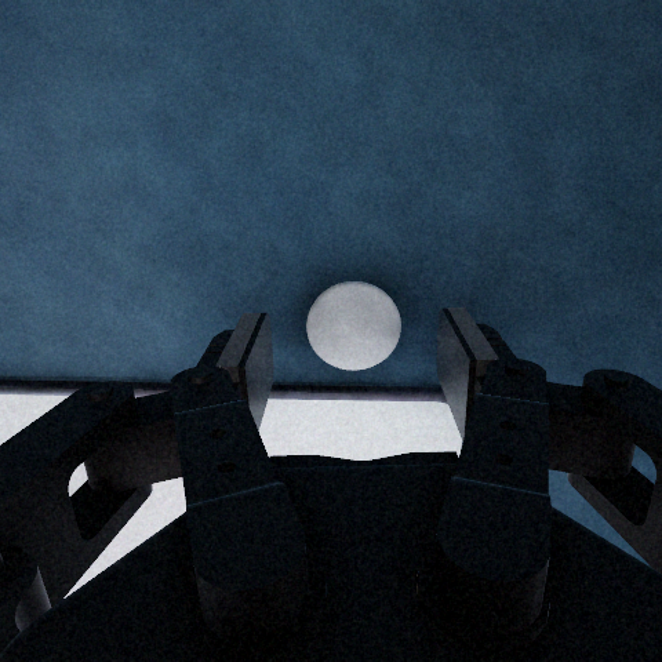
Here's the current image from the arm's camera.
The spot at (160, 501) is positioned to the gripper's left.
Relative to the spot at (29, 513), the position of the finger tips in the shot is higher.
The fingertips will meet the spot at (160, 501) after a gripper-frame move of 2.7 inches left, 2.7 inches down and 0.6 inches forward.
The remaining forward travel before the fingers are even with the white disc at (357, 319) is 0.4 inches.
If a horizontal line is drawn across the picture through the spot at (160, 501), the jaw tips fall above it.
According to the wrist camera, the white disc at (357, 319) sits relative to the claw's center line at 0.2 inches up.
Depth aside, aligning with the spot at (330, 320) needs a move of 0.3 inches left and 0.2 inches up.
